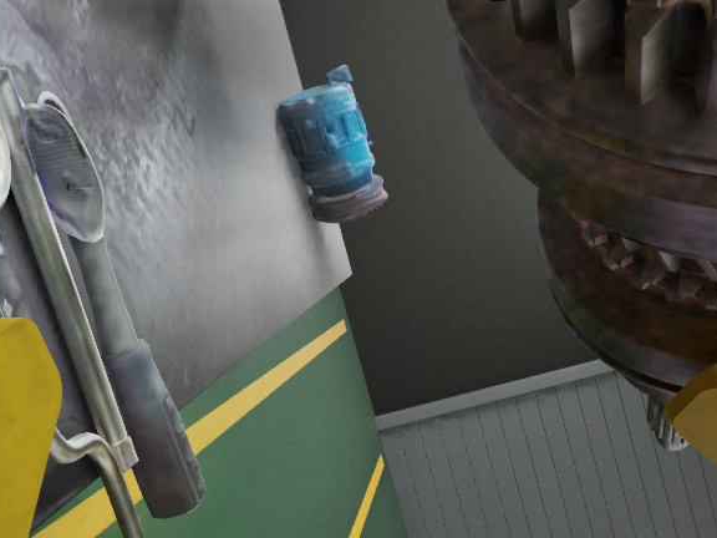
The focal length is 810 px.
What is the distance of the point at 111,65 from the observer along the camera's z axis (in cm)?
63.1

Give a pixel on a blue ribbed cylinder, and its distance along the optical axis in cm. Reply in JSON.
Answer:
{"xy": [341, 148], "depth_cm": 123.5}

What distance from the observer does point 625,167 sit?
0.094m

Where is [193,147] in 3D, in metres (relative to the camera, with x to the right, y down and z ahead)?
(-0.157, -0.116, 0.785)

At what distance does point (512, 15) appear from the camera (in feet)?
0.324

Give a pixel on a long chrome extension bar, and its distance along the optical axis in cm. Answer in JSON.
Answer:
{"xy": [93, 374], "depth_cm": 44.4}

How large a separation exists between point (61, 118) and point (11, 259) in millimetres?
80

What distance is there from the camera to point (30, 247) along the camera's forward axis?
1.441ft

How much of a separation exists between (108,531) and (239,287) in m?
1.212

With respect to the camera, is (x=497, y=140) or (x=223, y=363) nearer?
(x=497, y=140)

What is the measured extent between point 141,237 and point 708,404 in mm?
517

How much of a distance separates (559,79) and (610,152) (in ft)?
0.037

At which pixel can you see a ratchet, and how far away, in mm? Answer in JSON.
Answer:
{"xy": [74, 213], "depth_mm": 446}

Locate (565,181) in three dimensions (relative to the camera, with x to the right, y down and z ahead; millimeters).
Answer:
(26, -11, 101)

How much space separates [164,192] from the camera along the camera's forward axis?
67.4cm

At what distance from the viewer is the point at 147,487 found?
0.483 meters

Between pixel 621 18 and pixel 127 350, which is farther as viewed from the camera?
pixel 127 350

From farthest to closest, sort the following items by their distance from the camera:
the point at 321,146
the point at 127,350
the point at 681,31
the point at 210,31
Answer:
the point at 321,146 > the point at 210,31 > the point at 127,350 > the point at 681,31

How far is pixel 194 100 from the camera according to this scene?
2.730ft

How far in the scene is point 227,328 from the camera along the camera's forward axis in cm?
73.9
